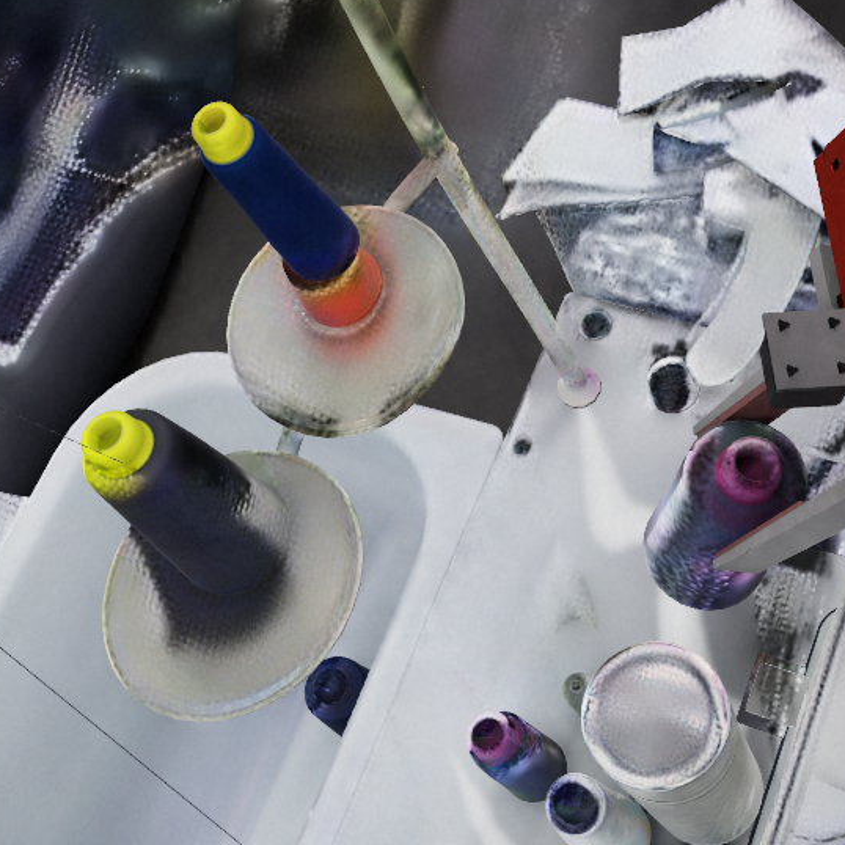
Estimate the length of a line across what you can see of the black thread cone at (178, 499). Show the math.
Actual size ~ 4.5 cm
Opposite edges: (149, 543), (213, 449)
Size in pixels = sqrt((213 - 149)**2 + (543 - 449)**2) = 114 px
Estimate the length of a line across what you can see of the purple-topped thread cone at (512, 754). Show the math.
Actual size ~ 3.4 cm
Opposite edges: (493, 779), (534, 727)
Size in pixels = sqrt((534 - 493)**2 + (779 - 727)**2) = 66 px
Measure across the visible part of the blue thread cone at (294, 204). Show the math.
Actual size ~ 2.9 cm
Opposite edges: (259, 229), (320, 187)
Size in pixels = sqrt((320 - 259)**2 + (229 - 187)**2) = 74 px
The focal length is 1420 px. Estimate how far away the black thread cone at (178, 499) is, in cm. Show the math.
Distance from the camera = focal length * actual size / size in pixels = 1420 * 4.5 / 114 = 56.1 cm
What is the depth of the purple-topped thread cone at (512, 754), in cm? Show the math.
Distance from the camera = focal length * actual size / size in pixels = 1420 * 3.4 / 66 = 73.2 cm
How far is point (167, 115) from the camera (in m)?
1.767
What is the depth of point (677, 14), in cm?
184.5
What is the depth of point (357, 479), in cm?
102.8
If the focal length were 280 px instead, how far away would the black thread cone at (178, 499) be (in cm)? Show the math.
Distance from the camera = focal length * actual size / size in pixels = 280 * 4.5 / 114 = 11.1 cm
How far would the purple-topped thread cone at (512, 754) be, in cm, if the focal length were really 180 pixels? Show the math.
Distance from the camera = focal length * actual size / size in pixels = 180 * 3.4 / 66 = 9.3 cm
